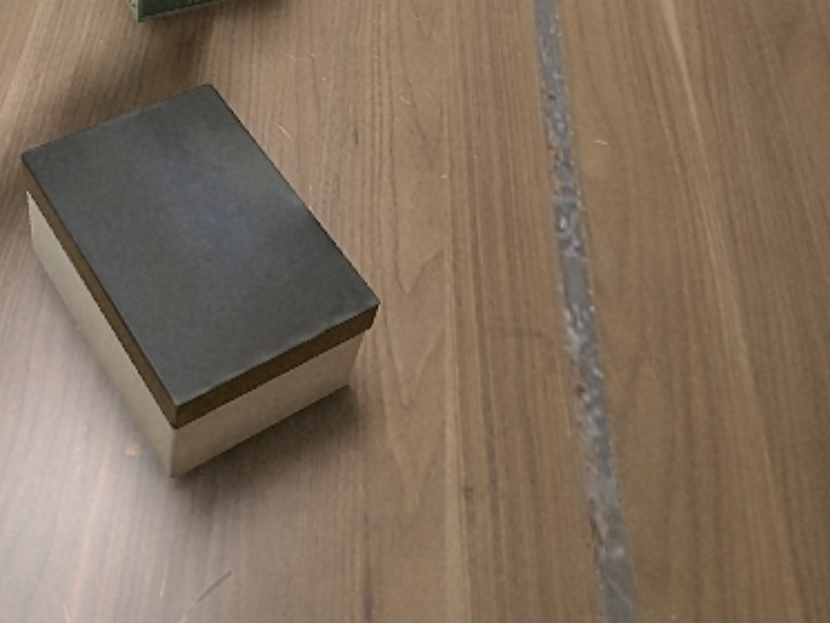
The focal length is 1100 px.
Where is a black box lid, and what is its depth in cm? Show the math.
Pixel: (196, 192)
Opposite edges: (95, 301), (288, 184)
Size in pixels = √((288 − 95)² + (301 − 184)²) = 226 px
Physical size ≈ 11.6 cm
Distance from the camera = focal length × physical size ÷ size in pixels = 1100 × 11.6 ÷ 226 = 56.5 cm
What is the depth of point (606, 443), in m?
0.59
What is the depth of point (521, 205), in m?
0.69
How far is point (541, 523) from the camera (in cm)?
55.6
